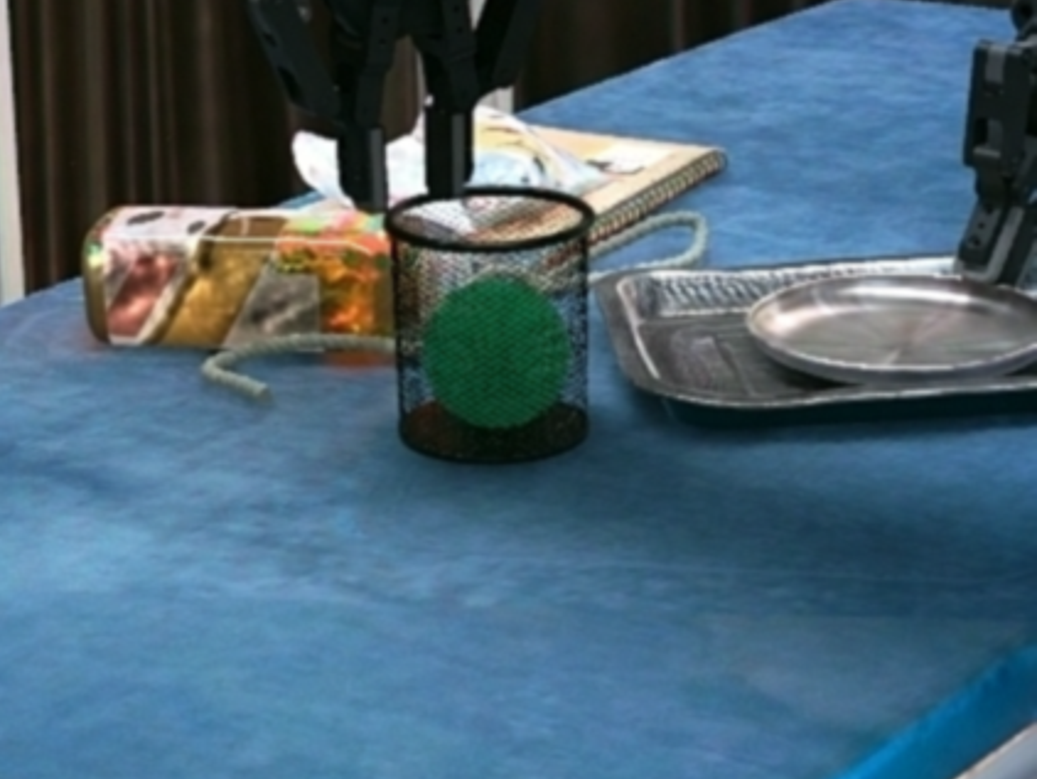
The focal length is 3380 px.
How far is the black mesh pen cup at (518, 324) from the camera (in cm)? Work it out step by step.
Real size ≈ 8.1 cm
Edge pixels: (393, 324), (587, 324)
Size in pixels = 587 - 393 = 194 px
Depth = focal length · real size / size in pixels = 3380 · 8.1 / 194 = 141.1 cm
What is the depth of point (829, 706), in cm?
117.0
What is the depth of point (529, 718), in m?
1.171
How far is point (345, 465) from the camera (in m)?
1.417
